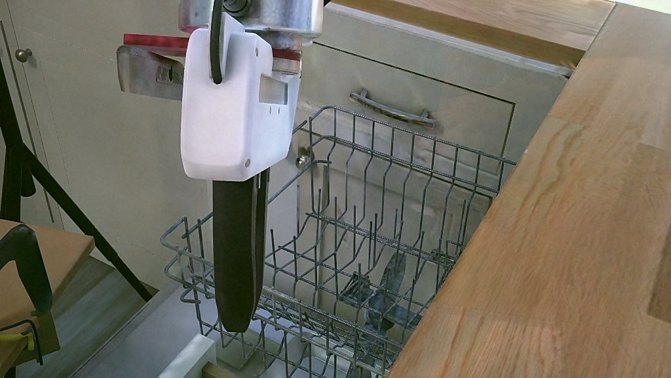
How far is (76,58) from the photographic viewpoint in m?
1.41

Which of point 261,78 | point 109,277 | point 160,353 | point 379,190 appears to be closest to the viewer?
point 261,78

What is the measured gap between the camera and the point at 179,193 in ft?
4.85

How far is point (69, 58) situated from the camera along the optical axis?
4.662 ft

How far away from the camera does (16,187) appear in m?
1.14

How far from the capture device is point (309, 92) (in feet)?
3.77

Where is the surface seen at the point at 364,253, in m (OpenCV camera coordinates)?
(0.053, 0.118, 1.301)

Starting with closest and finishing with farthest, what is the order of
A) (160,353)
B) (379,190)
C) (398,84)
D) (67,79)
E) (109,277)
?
(398,84), (379,190), (160,353), (67,79), (109,277)

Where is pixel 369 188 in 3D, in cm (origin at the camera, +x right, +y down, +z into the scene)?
(5.8, -0.2, 120.7)

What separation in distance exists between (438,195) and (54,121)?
909 millimetres

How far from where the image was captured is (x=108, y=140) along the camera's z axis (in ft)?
4.93

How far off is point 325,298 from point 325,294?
0.01 m

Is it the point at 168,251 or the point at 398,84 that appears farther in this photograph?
the point at 168,251

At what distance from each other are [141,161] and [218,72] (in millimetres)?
1196

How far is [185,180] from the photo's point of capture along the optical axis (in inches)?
56.79

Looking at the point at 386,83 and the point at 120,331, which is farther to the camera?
the point at 120,331

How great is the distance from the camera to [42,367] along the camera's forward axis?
158.5 centimetres

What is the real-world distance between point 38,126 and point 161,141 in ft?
1.26

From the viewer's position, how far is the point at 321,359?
1.34 metres

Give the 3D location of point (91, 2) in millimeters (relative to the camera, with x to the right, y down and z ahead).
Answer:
(-446, -340, 1302)

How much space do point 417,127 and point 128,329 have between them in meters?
0.69

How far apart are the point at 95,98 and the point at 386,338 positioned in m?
0.99

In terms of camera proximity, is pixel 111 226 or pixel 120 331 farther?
pixel 111 226
